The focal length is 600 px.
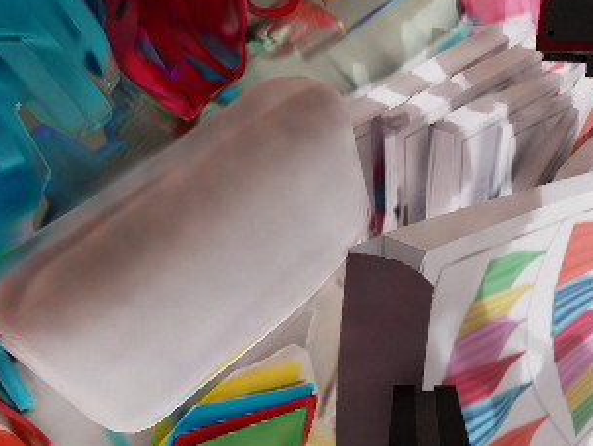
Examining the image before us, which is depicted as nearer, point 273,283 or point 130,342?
point 130,342

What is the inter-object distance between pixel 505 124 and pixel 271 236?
191 millimetres

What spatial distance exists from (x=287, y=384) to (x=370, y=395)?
311 millimetres

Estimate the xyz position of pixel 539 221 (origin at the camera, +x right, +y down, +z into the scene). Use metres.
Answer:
(0.098, -0.001, 0.230)

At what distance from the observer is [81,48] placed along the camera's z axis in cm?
28.2

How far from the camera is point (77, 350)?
287 mm

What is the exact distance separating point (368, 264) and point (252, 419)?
29.5cm

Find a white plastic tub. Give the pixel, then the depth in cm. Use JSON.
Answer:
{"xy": [148, 260], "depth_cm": 29.1}

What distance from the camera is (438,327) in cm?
21.2

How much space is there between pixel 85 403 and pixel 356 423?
0.568 feet

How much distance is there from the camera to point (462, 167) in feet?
1.266

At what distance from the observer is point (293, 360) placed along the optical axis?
0.484 metres

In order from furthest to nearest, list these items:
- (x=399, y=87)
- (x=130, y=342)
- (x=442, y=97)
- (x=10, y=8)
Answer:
(x=399, y=87) → (x=442, y=97) → (x=130, y=342) → (x=10, y=8)

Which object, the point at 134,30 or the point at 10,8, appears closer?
the point at 10,8

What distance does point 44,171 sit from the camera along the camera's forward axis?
0.287 meters

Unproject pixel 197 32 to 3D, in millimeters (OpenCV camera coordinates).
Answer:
(-45, -90, 297)

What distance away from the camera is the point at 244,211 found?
312 millimetres

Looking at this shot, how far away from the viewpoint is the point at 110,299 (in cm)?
28.7
